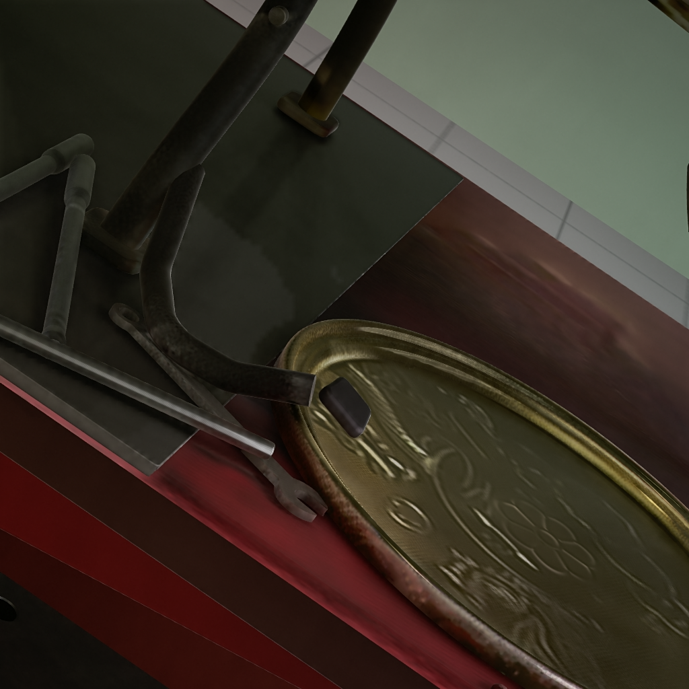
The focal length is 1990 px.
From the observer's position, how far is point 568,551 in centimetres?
86.1

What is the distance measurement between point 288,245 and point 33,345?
27.7 centimetres

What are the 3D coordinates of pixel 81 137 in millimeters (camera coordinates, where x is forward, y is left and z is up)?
(918, 121, 95)

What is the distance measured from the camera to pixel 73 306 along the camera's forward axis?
0.79 m

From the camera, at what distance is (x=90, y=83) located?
1029 millimetres

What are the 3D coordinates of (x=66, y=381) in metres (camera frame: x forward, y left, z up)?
(0.735, 0.102, -0.014)

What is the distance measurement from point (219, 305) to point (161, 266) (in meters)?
0.06

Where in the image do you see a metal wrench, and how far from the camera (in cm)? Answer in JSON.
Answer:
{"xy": [140, 334], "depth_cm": 79.2}

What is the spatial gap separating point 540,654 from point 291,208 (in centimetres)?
35.3

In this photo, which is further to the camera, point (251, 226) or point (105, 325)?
point (251, 226)

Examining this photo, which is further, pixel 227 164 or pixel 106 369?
pixel 227 164

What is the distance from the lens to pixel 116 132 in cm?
98.8

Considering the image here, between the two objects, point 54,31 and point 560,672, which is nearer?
point 560,672

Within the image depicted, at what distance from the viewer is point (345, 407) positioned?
0.78 metres

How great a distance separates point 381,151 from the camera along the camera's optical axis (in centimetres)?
122.7

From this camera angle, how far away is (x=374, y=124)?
1269mm

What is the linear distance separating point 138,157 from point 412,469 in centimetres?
23.8

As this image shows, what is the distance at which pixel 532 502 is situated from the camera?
88.4cm
